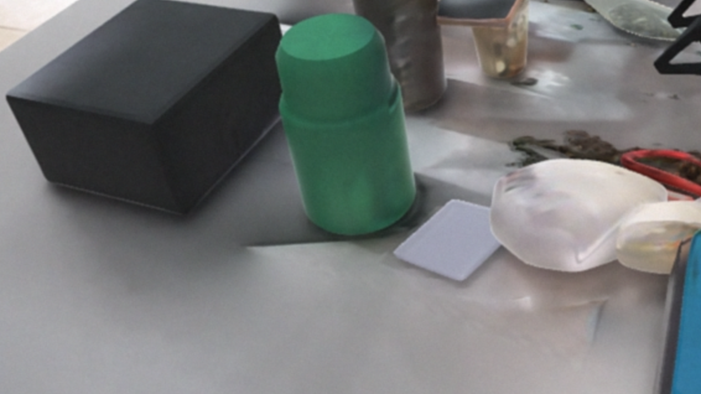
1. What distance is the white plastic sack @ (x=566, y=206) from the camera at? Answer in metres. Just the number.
0.687
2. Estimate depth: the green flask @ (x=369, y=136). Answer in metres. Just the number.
0.724
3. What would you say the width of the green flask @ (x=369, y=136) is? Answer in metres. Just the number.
0.102
